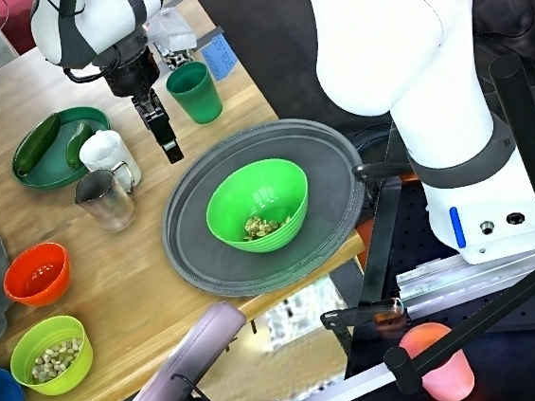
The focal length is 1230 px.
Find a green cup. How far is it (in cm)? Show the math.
Pixel: (200, 107)
Opposite edges: (178, 68), (218, 115)
Apparent size = sqrt((218 - 178)**2 + (115 - 68)**2) = 62 px
Physical size ~ 10.3 cm
Distance from the camera = focal length * physical size / apparent size = 1230 * 10.3 / 62 = 204.3 cm
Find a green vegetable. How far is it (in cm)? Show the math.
Pixel: (24, 163)
Opposite edges: (17, 170), (59, 113)
Apparent size = sqrt((59 - 17)**2 + (170 - 113)**2) = 71 px
Physical size ~ 13.0 cm
Distance from the camera = focal length * physical size / apparent size = 1230 * 13.0 / 71 = 225.2 cm
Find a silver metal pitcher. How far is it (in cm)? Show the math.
Pixel: (97, 191)
Opposite edges: (96, 169), (118, 231)
Apparent size = sqrt((118 - 96)**2 + (231 - 169)**2) = 66 px
Physical size ~ 10.2 cm
Distance from the camera = focal length * physical size / apparent size = 1230 * 10.2 / 66 = 190.1 cm
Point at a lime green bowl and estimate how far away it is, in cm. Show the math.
Pixel: (51, 326)
Opposite edges: (13, 377), (87, 339)
Apparent size = sqrt((87 - 13)**2 + (377 - 339)**2) = 83 px
Physical size ~ 11.8 cm
Distance from the camera = focal length * physical size / apparent size = 1230 * 11.8 / 83 = 174.9 cm
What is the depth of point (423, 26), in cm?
132.6
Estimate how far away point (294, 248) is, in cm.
177.4
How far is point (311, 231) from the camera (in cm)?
178.5
